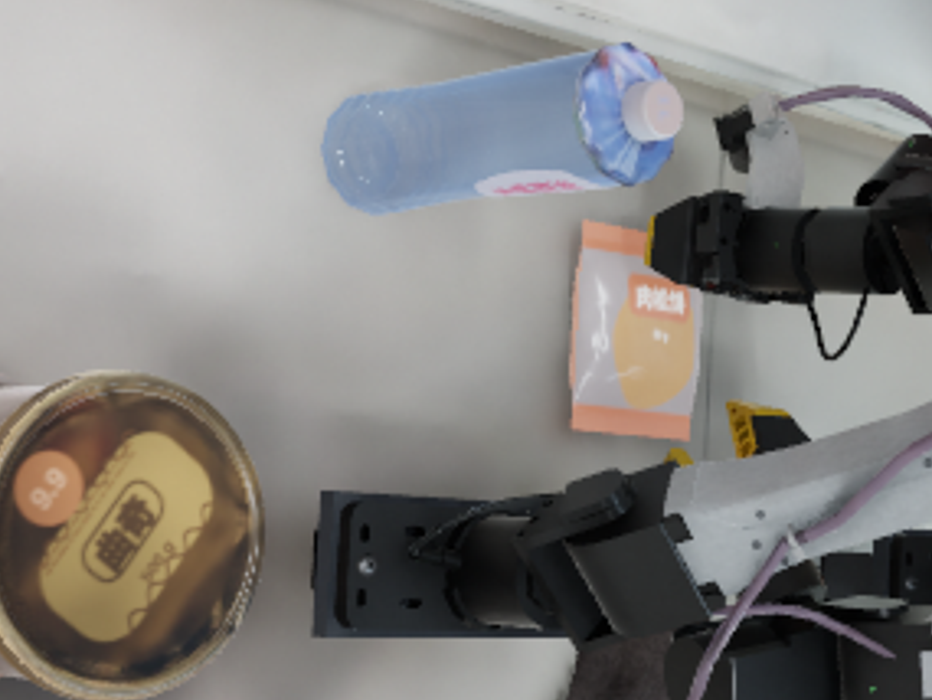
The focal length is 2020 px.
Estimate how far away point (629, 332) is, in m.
1.398
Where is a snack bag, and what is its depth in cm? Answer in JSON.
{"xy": [613, 384], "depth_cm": 139.5}
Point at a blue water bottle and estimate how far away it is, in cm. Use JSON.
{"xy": [397, 171], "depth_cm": 120.9}
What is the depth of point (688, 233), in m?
1.356
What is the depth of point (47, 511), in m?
0.924
